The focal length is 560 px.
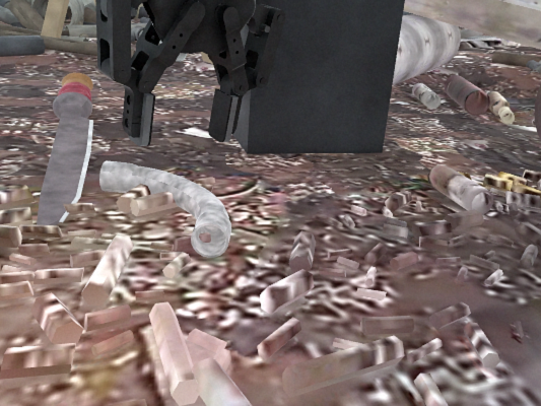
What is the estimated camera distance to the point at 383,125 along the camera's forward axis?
548 mm

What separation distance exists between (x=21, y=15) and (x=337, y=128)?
0.763 metres

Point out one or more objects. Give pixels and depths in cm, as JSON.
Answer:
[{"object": "white curved pipe bend", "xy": [203, 208], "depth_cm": 35.1}, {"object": "knife", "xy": [69, 134], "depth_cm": 50.3}, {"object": "short thick cylinder", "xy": [450, 178], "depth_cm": 44.6}, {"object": "scrap pipe", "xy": [429, 100], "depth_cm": 85.0}]

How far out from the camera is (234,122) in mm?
434

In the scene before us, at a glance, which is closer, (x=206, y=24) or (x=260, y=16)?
(x=206, y=24)

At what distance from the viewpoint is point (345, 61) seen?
51.3 centimetres

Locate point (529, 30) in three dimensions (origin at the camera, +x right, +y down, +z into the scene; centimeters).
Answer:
(42.8, -28.5, 91.0)

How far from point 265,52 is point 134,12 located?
0.109 m

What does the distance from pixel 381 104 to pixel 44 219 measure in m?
0.330

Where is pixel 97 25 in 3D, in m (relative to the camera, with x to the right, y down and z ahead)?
(-0.109, -0.112, 0.354)

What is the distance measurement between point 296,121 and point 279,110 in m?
0.021

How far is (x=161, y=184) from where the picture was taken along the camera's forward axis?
39.5 centimetres

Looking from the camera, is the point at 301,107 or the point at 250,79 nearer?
the point at 250,79

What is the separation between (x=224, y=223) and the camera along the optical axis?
0.330 meters

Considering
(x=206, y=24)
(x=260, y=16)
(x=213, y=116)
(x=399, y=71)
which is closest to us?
(x=206, y=24)

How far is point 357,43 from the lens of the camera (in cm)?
51.0

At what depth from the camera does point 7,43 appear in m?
0.829

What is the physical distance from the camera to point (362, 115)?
538 millimetres
